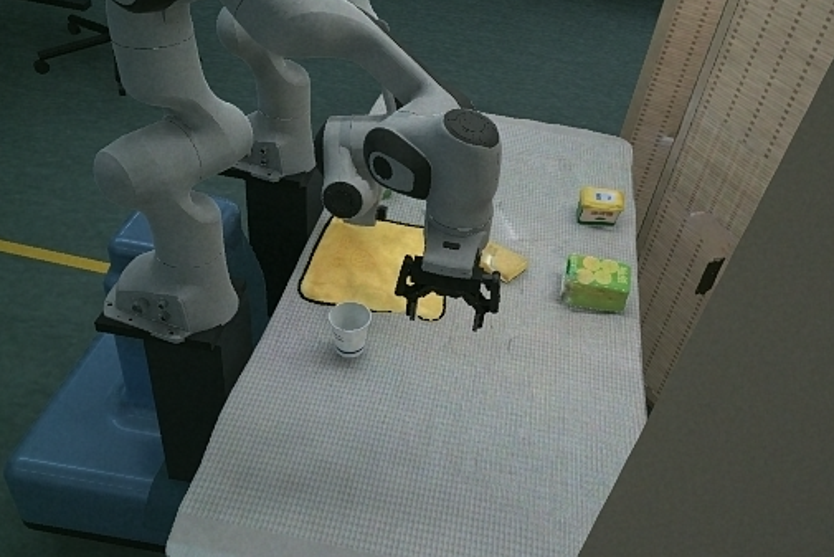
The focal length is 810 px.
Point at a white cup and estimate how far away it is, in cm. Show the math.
Location: (349, 338)
Opposite edges: (350, 301), (350, 357)
Size in the image = 357 - 301 = 56 px
True size ≈ 9.9 cm
Distance = focal length × true size / size in the image = 810 × 9.9 / 56 = 143.2 cm
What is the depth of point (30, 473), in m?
1.665
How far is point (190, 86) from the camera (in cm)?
118.2
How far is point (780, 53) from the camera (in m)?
1.785
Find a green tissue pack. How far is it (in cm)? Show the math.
Location: (578, 276)
Opposite edges: (561, 277), (628, 288)
Size in the image = √((628 - 561)² + (288 - 277)²) = 68 px
True size ≈ 13.7 cm
Distance = focal length × true size / size in the image = 810 × 13.7 / 68 = 163.2 cm
